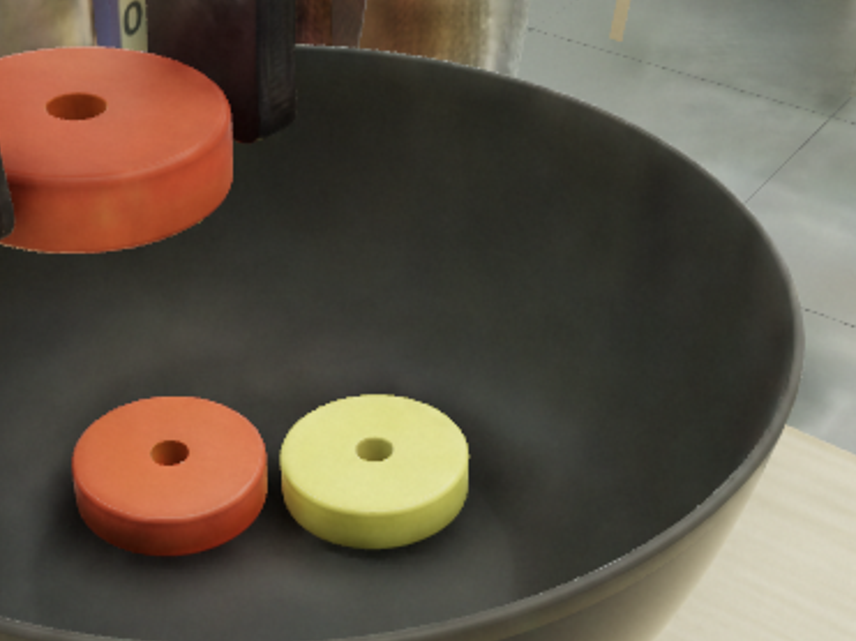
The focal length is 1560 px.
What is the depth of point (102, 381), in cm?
31.9
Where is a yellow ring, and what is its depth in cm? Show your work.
Location: (386, 480)
Opposite edges: (282, 471), (467, 471)
Span in pixels = 467 - 282 = 185 px
Physical span: about 3.5 cm
Distance from the camera = focal length * physical span / span in pixels = 1560 * 3.5 / 185 = 29.5 cm
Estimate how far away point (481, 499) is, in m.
0.306
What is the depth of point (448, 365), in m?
0.325
